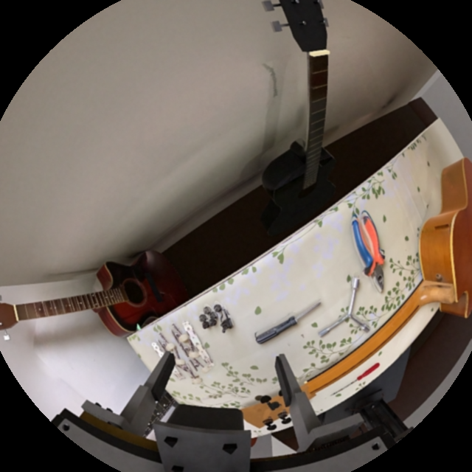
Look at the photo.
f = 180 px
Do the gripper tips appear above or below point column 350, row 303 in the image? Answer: Below.
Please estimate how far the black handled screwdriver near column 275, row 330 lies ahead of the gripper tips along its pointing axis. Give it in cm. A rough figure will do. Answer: 16 cm.
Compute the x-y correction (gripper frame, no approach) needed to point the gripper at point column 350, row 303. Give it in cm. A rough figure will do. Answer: 23 cm to the right, 4 cm down.
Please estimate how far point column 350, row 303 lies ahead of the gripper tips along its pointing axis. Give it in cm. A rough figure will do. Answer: 16 cm.
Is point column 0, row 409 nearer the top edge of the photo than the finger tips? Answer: No.
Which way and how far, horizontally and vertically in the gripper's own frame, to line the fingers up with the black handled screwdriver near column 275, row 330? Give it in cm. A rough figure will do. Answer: 8 cm to the right, 7 cm down.
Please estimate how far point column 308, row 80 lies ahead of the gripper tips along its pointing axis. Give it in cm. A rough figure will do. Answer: 13 cm.
